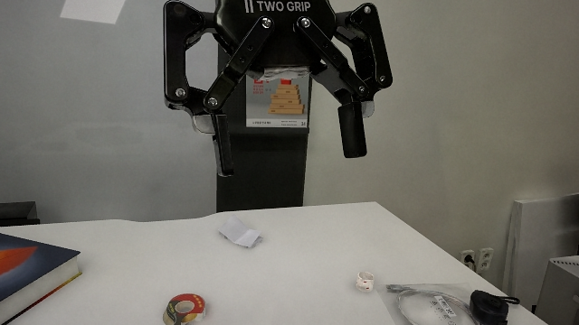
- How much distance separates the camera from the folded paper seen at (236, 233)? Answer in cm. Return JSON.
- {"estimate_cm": 81}
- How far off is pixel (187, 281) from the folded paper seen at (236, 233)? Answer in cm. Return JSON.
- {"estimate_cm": 18}
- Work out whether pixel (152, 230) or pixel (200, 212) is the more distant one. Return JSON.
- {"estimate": "pixel (200, 212)"}
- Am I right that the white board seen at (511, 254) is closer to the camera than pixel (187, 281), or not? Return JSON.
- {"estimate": false}
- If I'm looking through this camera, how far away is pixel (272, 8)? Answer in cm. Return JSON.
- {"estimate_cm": 23}
